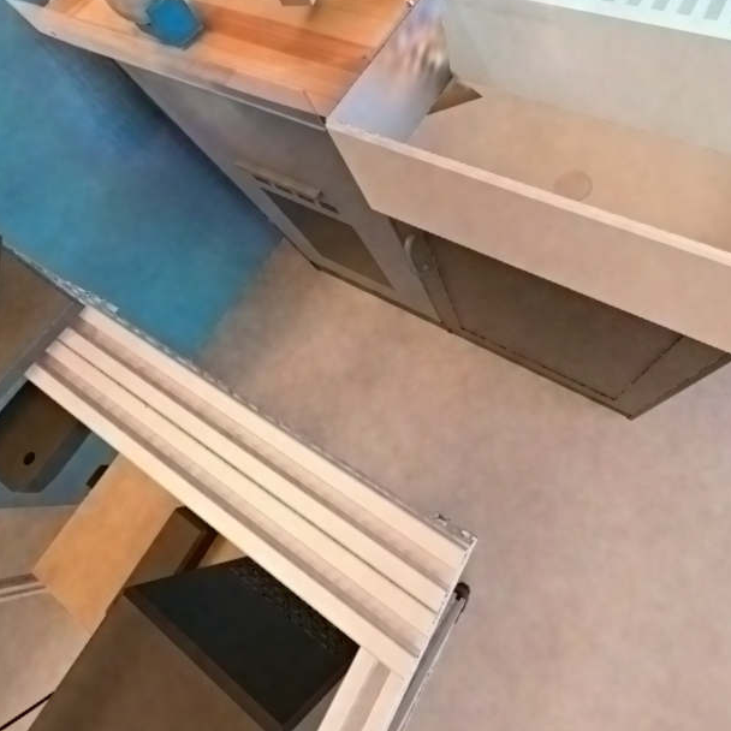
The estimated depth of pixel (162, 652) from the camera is 359 millimetres.
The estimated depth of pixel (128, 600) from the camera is 379 millimetres.
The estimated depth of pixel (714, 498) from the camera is 570 millimetres.
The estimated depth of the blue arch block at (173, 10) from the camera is 361 millimetres.
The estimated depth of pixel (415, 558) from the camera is 155 millimetres.
